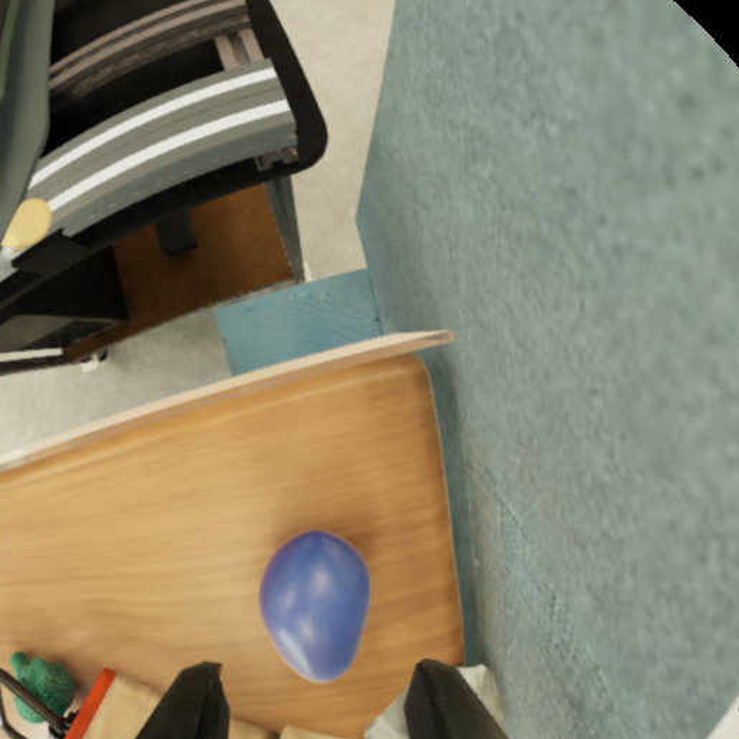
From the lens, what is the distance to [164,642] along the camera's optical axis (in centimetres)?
13.3

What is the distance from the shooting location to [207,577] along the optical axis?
13.4 cm

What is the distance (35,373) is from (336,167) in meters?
0.90

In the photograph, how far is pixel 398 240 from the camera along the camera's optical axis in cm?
18.9

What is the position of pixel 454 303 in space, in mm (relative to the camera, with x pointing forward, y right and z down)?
(134, 30, -24)

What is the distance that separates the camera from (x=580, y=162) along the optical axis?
5.0cm

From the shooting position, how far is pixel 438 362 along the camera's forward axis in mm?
175

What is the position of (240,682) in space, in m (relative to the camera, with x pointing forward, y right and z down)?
(0.140, -0.061, 0.159)

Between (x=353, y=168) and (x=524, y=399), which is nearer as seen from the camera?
(x=524, y=399)

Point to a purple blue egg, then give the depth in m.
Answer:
[325, 633], 0.099 m

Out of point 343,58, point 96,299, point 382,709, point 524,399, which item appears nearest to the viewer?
point 524,399

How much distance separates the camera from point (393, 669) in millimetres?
151

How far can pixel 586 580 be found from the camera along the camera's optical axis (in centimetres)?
7.0

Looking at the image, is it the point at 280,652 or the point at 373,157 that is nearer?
the point at 280,652

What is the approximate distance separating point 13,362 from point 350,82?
93.7 cm

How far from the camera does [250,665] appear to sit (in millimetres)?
140

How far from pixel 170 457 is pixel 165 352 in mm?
735
